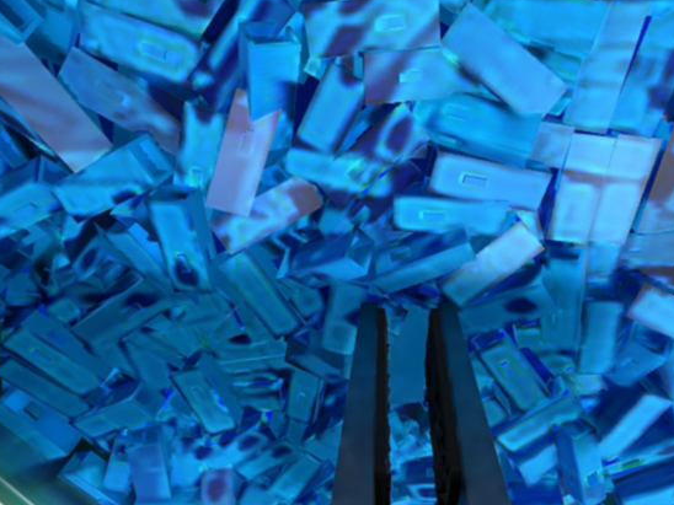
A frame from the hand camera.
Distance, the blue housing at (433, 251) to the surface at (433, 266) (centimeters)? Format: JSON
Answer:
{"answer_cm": 0.5}
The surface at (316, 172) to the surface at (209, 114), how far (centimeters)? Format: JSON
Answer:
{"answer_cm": 2.5}
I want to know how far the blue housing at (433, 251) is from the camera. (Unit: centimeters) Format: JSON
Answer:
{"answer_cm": 10.8}
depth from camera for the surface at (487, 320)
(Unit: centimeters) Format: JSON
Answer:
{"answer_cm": 11.5}
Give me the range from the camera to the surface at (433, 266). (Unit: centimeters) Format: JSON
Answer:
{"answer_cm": 11.1}
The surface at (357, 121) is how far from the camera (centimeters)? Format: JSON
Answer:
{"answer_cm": 11.0}
